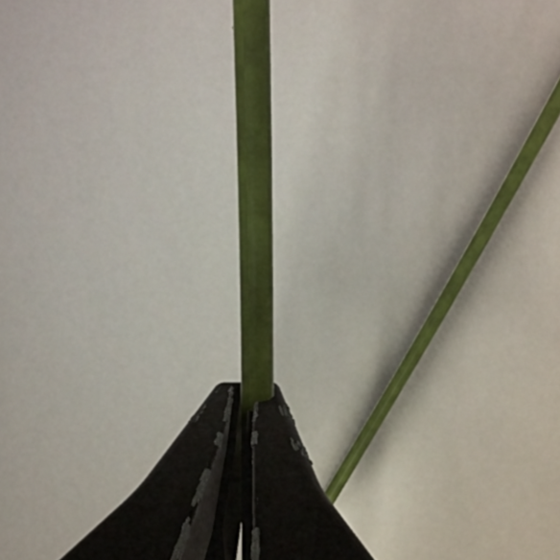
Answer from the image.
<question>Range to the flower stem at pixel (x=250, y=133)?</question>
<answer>84 millimetres</answer>
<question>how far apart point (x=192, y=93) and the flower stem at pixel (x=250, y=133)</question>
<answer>152 millimetres</answer>
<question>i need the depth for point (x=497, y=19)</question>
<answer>202 millimetres</answer>
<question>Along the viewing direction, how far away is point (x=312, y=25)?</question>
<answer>216 millimetres</answer>
